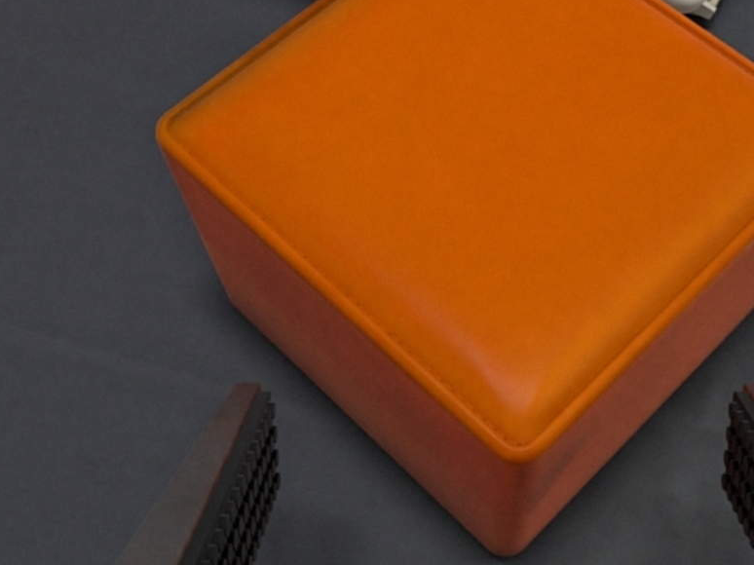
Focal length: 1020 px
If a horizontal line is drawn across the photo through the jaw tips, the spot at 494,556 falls below it.
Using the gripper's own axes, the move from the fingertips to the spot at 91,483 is 0.097 meters to the left, 0.037 meters down and 0.039 meters forward.
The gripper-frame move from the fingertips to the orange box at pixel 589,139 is 0.018 meters to the right, 0.050 meters up and 0.017 meters forward.
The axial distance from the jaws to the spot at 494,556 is 0.026 meters.
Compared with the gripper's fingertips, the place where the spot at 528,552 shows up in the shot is lower.
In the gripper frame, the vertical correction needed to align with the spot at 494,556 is 0.049 meters down.
